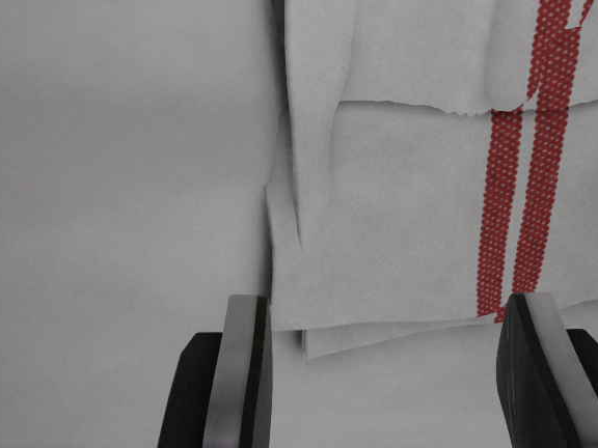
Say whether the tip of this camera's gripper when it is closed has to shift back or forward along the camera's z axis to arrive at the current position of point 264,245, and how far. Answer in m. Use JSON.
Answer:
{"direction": "forward", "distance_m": 0.085}

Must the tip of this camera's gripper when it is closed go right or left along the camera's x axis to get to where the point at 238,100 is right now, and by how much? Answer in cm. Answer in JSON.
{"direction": "left", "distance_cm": 3.1}

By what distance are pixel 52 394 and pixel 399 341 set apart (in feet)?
0.362

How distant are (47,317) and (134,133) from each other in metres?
0.058

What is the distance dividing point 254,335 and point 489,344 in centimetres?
17.3

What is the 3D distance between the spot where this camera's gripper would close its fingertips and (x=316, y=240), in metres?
0.083

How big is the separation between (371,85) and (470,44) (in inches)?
1.11

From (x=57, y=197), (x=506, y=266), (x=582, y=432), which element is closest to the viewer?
(x=582, y=432)

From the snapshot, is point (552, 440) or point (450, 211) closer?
point (552, 440)

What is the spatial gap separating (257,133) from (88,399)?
95 millimetres

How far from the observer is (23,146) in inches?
7.38

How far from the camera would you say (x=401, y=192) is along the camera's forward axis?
8.57 inches

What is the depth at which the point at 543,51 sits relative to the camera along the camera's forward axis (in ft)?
0.697

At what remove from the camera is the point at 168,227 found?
210 mm

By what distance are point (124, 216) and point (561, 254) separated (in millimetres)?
138

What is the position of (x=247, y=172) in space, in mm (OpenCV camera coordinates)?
(-14, -14, 210)

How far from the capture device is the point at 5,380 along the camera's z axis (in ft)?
0.715

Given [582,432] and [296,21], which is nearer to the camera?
[582,432]

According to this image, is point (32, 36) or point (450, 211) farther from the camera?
point (450, 211)

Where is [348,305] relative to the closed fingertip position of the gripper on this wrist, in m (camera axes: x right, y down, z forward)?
(0.000, 0.006, 0.093)

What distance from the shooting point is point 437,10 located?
19.4 centimetres

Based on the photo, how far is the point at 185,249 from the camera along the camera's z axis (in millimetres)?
215

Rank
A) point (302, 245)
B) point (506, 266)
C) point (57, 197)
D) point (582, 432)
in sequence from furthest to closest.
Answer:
point (506, 266) → point (302, 245) → point (57, 197) → point (582, 432)

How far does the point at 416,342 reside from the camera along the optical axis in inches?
10.30

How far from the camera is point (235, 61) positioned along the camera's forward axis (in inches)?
7.61

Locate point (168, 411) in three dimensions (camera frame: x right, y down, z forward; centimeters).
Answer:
(-1.9, 2.7, 11.2)

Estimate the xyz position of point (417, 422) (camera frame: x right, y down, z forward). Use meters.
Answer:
(0.043, 0.073, 0.282)
